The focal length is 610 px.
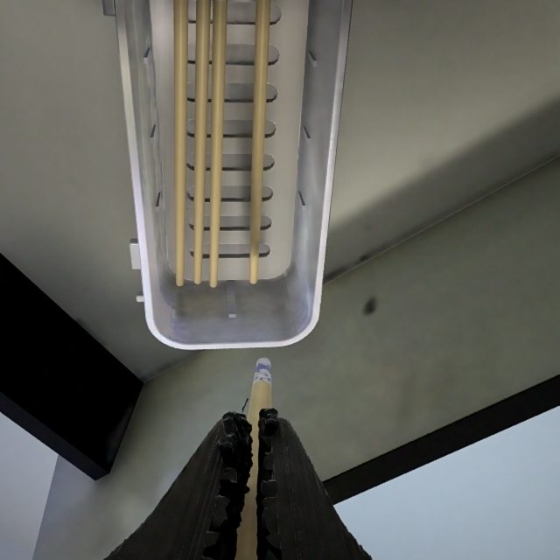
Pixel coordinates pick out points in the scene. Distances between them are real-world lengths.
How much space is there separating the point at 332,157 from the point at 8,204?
0.192m

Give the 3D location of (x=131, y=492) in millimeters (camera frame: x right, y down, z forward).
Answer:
(-89, 128, 364)

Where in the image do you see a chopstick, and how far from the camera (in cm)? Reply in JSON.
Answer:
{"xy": [199, 210], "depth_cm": 34.9}

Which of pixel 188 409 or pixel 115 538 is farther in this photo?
pixel 188 409

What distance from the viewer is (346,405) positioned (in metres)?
0.321

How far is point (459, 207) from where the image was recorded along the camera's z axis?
0.380 metres

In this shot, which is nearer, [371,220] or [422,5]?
[422,5]

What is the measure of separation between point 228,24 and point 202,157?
2.73 inches

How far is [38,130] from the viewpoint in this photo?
0.325 meters

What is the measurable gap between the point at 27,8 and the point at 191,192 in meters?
0.123

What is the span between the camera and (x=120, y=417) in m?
0.409

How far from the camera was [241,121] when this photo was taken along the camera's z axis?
0.332m

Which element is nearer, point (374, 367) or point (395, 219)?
point (374, 367)

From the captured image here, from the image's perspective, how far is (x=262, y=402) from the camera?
0.181m

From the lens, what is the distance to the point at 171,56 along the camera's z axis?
30.4 cm

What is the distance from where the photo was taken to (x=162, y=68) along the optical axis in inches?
12.10

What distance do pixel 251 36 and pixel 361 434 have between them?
0.677 feet

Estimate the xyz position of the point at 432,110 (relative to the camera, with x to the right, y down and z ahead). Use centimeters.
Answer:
(8.6, -9.5, 34.2)
